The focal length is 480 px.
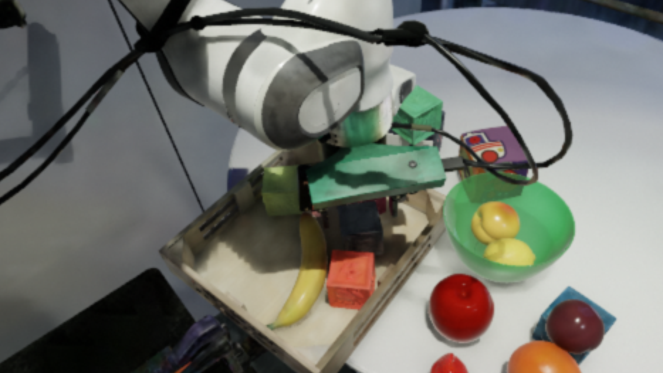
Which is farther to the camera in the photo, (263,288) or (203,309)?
(203,309)

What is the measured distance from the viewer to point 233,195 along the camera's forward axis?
70.5 centimetres

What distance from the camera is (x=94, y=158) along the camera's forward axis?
1157 millimetres

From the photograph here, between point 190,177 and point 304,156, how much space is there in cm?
70.3

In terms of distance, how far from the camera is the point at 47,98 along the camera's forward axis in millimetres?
1015

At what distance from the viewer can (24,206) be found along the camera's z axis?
1105 millimetres

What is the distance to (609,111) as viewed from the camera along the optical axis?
823mm

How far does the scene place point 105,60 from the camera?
1.053 meters

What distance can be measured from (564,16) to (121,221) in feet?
3.978

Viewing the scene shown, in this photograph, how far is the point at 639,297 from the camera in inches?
23.20

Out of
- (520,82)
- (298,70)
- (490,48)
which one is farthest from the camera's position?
(490,48)

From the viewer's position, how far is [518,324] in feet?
1.902

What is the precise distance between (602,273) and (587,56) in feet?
1.678

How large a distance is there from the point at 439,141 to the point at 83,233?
979 mm

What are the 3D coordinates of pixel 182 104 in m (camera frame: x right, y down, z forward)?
(-0.389, -0.215, 1.241)

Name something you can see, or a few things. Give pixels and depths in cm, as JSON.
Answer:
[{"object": "red apple", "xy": [452, 307], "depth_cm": 53.0}, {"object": "dark red toy plum", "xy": [574, 326], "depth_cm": 47.3}, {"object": "banana", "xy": [298, 298], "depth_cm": 58.8}, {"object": "red block", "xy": [357, 287], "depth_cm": 57.1}, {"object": "peach", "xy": [496, 220], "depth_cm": 61.6}]

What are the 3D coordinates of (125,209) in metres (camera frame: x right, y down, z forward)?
(-0.562, 0.062, 1.295)

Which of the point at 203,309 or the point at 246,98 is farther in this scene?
the point at 203,309
